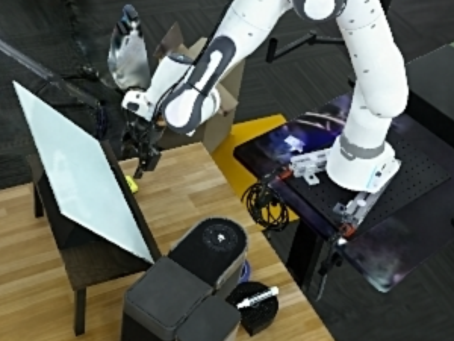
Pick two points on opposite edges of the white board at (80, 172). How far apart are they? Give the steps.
Real size ≈ 16.9 cm
Endpoints: (37, 188), (108, 163)
Size in pixels = √((108 - 37)² + (188 - 163)²) = 75 px
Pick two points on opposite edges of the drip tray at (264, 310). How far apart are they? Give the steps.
Real size ≈ 8.1 cm
Endpoints: (245, 318), (276, 306)
Size in pixels = √((276 - 245)² + (318 - 306)²) = 33 px
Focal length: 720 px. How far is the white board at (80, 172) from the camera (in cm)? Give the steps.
Distance from the camera = focal length × real size / size in pixels = 720 × 16.9 / 75 = 162.2 cm
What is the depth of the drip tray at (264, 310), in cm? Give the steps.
Distance from the camera = focal length × real size / size in pixels = 720 × 8.1 / 33 = 176.7 cm
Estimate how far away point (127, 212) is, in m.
1.586
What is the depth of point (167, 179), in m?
1.990
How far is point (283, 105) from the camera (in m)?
3.531
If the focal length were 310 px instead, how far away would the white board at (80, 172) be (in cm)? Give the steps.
Distance from the camera = focal length × real size / size in pixels = 310 × 16.9 / 75 = 69.9 cm
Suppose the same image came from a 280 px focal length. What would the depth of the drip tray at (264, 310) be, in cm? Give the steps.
Distance from the camera = focal length × real size / size in pixels = 280 × 8.1 / 33 = 68.7 cm
